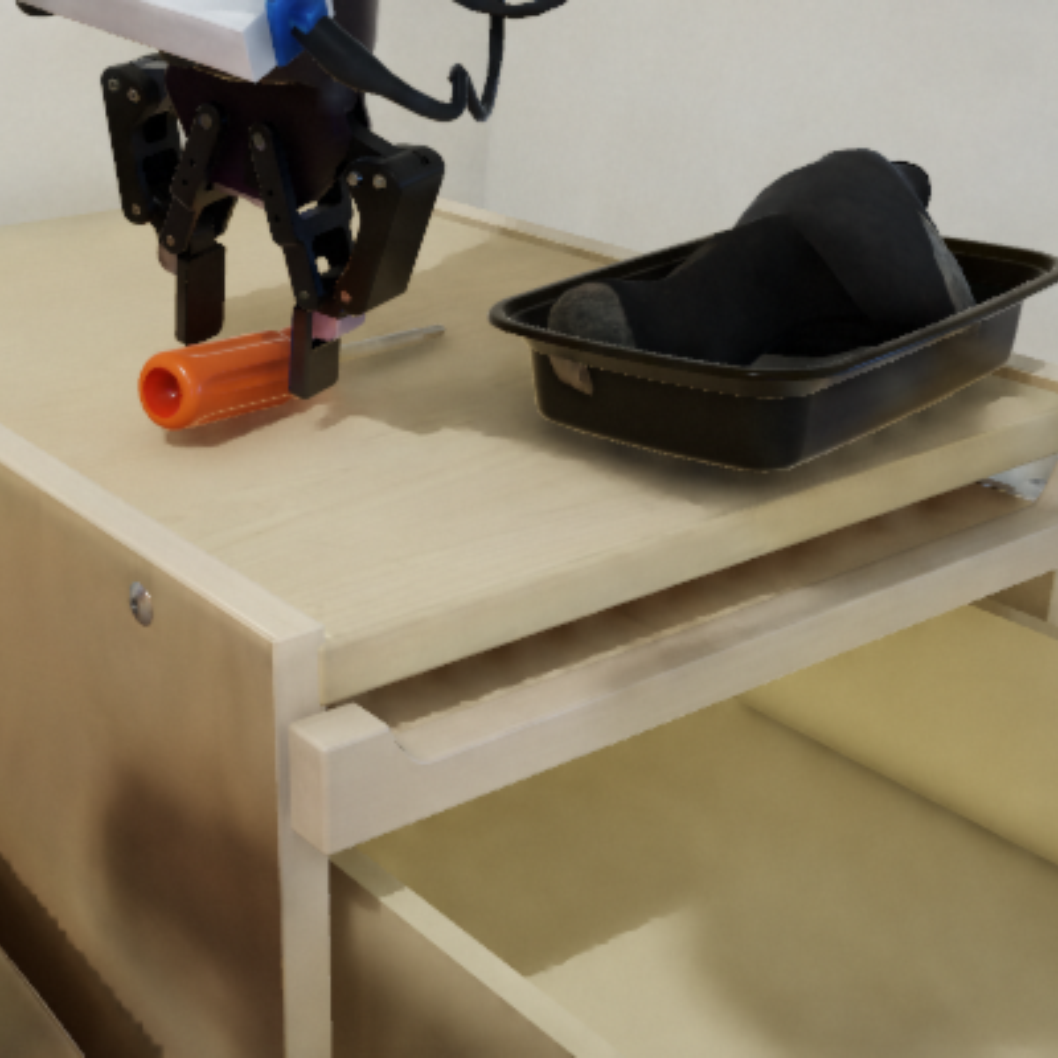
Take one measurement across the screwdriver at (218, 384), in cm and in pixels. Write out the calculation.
True size ≈ 2.9 cm
Endpoints: (210, 341), (225, 417)
Size in pixels = sqrt((225 - 210)^2 + (417 - 341)^2) = 77 px
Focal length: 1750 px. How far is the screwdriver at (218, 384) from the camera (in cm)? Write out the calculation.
Depth = focal length * true size / size in pixels = 1750 * 2.9 / 77 = 65.9 cm
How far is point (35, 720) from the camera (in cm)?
66.1
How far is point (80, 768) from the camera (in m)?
0.635
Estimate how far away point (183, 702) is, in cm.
55.0
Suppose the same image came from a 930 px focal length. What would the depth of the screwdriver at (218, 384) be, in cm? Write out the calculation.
Depth = focal length * true size / size in pixels = 930 * 2.9 / 77 = 35.0 cm
